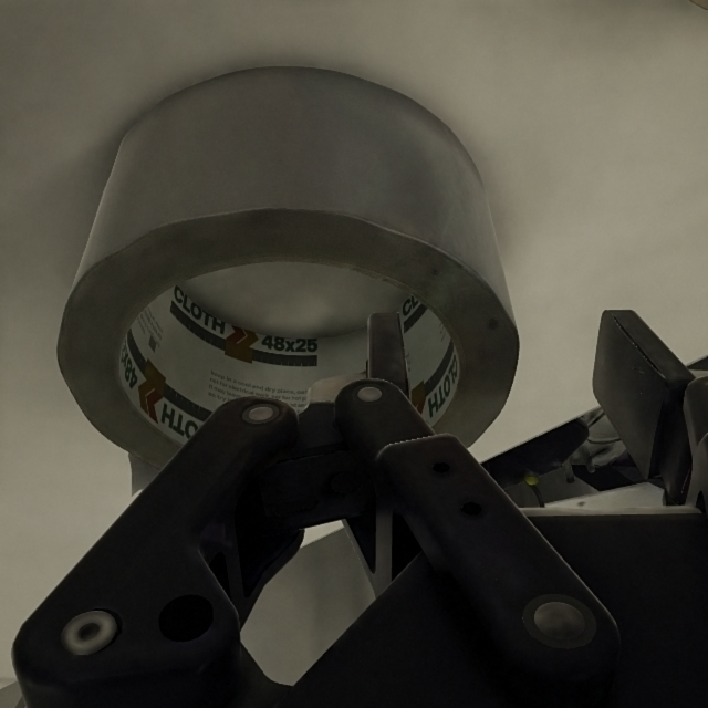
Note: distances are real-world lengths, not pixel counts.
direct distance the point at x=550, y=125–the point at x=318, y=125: 60 millimeters
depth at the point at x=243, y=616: 109 millimeters
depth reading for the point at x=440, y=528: 84 millimeters
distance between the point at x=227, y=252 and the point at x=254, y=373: 81 millimeters
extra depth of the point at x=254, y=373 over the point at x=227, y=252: 77 millimeters
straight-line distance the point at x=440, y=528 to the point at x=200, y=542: 31 millimeters
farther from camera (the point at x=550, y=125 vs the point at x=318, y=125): the point at x=550, y=125
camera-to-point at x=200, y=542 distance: 91 millimeters
